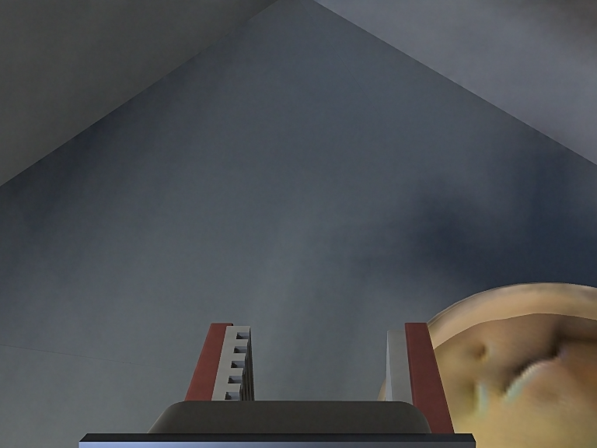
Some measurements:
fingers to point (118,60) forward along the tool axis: 213 millimetres
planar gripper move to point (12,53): Left: 103 millimetres / up: 10 millimetres
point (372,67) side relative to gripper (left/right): Right
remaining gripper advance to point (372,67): 290 millimetres
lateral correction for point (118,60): Left
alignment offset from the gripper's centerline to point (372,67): Right: 17 millimetres / down: 37 millimetres
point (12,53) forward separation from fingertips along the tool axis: 157 millimetres
